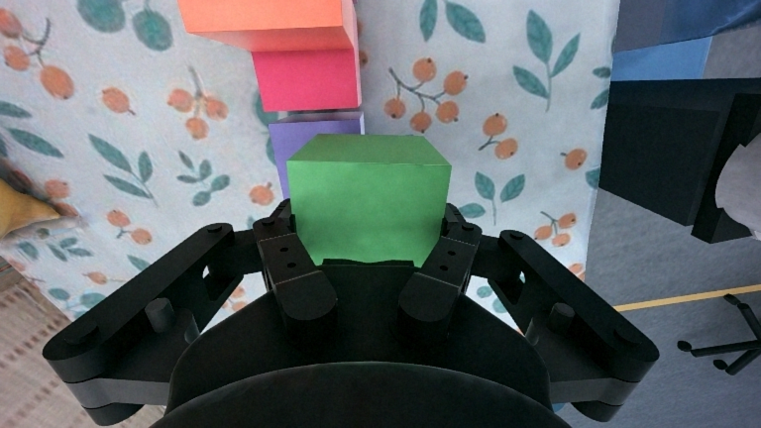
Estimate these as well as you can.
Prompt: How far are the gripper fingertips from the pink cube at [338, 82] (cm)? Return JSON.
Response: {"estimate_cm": 9.9}

